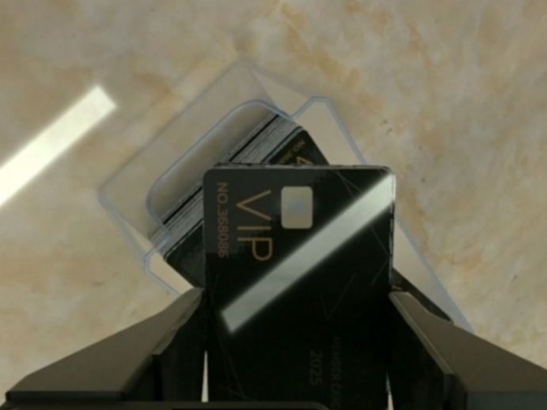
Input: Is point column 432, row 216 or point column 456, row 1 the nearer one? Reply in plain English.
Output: Comparing how far point column 432, row 216 and point column 456, row 1 are from the camera, the nearer is point column 456, row 1.
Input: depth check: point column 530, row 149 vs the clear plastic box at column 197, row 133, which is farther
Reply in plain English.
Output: Between point column 530, row 149 and the clear plastic box at column 197, row 133, the one lying at greater depth is point column 530, row 149.
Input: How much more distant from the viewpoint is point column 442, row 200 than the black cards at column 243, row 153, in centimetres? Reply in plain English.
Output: Relative to the black cards at column 243, row 153, point column 442, row 200 is further back by 9.9 centimetres.
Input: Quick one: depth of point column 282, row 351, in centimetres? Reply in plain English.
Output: The camera sees point column 282, row 351 at a depth of 19.1 centimetres.
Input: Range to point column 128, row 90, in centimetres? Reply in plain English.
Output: The distance from the camera to point column 128, row 90 is 27.6 centimetres.
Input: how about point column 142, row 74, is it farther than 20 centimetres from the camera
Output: Yes
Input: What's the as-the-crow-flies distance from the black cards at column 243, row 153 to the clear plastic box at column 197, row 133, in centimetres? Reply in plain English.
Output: The distance from the black cards at column 243, row 153 to the clear plastic box at column 197, row 133 is 3.6 centimetres.
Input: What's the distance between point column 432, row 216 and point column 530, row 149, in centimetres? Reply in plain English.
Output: The Euclidean distance from point column 432, row 216 to point column 530, row 149 measures 8.4 centimetres.
